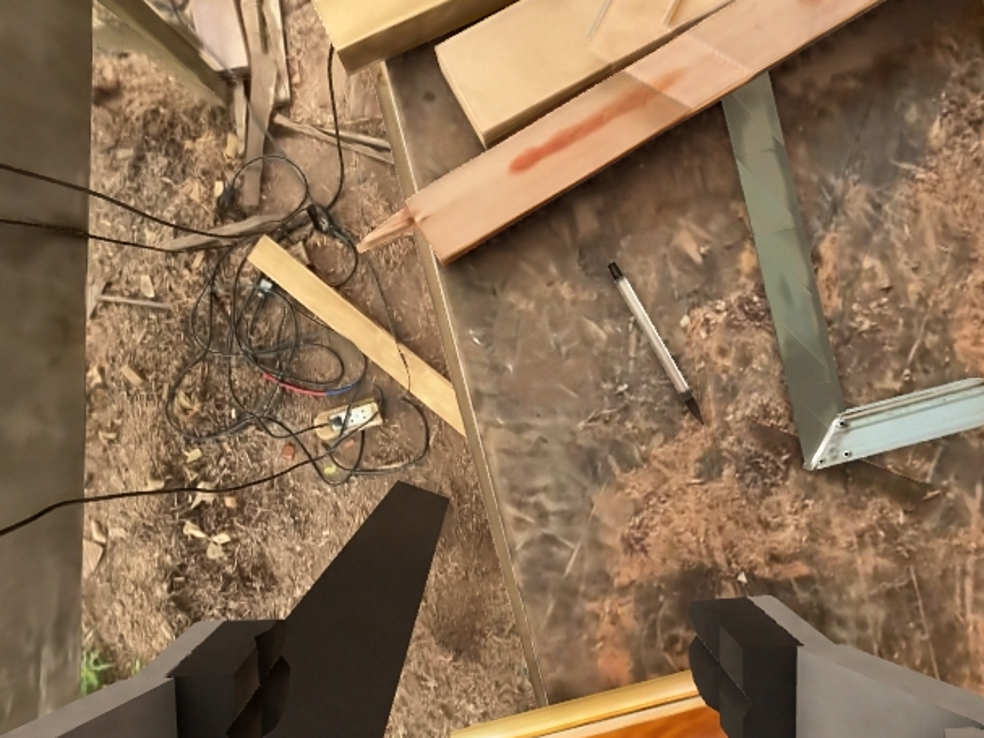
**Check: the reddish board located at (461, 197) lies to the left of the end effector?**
Yes

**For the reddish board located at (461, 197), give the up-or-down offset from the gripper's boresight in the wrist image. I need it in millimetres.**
up: 174

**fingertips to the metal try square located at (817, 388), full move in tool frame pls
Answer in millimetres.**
right: 262, up: 36, forward: 252

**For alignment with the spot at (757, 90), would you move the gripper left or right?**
right

